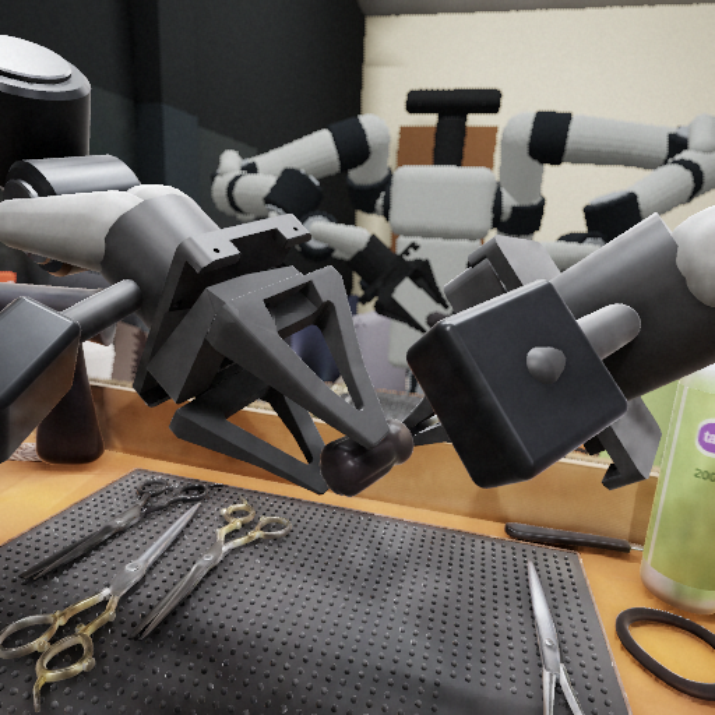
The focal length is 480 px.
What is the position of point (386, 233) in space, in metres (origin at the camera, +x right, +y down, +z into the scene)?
(0.026, -0.110, 0.428)

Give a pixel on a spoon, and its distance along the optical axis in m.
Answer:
[536,536], 0.409 m

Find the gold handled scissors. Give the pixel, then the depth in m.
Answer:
(134, 574), 0.317 m

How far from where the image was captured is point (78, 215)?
8.30 inches

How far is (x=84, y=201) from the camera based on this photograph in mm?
213

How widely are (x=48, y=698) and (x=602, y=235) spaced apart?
465 millimetres

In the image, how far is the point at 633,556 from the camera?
0.40m

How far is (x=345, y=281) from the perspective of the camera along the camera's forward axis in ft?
1.46

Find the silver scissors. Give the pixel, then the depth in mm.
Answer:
[545,641], 285 mm

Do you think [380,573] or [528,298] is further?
[380,573]

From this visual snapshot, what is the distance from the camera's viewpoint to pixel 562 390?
0.12 meters

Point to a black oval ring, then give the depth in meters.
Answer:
[622,634], 0.303 meters

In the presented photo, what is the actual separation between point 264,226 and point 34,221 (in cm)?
11.0

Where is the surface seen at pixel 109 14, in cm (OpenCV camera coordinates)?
(-23.0, -31.8, 44.6)

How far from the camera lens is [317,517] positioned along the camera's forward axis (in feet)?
1.38

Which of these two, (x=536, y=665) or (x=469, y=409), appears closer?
(x=469, y=409)

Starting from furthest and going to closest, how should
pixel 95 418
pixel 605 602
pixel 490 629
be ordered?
pixel 95 418 → pixel 605 602 → pixel 490 629

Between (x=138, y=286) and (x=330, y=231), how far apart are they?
257 mm

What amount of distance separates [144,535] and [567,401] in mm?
362

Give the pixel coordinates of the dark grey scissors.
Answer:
(63,557)

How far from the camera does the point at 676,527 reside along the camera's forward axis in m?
0.33

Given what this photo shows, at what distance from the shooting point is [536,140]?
1.264 feet
